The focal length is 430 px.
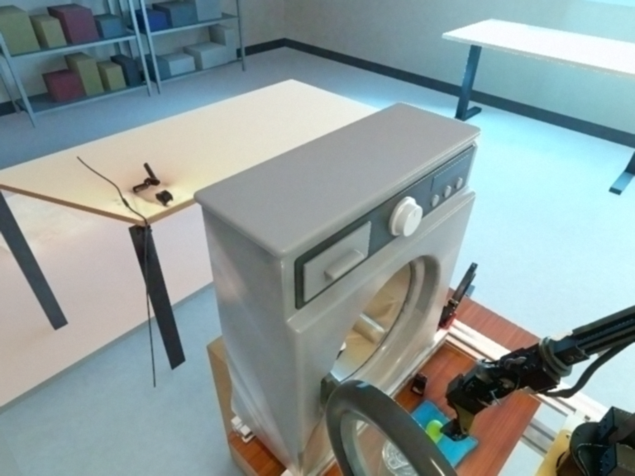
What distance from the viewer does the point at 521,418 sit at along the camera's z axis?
78.0 centimetres

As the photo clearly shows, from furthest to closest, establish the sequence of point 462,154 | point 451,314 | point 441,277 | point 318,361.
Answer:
point 451,314, point 441,277, point 462,154, point 318,361

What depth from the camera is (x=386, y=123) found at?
60.8cm

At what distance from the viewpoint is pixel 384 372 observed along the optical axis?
749mm

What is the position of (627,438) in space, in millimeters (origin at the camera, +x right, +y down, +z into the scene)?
(389, 251, 541)

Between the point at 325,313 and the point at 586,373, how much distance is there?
33.3 centimetres

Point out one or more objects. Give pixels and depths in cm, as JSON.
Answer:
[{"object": "white washing machine dial", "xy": [401, 216], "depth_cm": 50.4}, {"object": "grey washing machine soap drawer", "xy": [331, 267], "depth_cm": 44.4}]

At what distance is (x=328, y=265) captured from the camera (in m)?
0.443

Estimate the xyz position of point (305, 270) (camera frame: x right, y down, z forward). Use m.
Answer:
(-0.012, 0.031, 0.415)

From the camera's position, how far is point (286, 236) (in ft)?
1.312

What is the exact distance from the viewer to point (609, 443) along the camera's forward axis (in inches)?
22.53

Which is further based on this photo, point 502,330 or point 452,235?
point 502,330

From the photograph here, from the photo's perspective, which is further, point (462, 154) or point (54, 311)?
point (54, 311)

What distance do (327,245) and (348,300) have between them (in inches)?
3.55

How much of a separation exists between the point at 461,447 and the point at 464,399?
141mm

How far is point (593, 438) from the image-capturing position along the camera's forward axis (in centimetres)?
60.6

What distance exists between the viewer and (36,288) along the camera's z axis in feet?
5.570

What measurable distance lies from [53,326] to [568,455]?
1906 millimetres
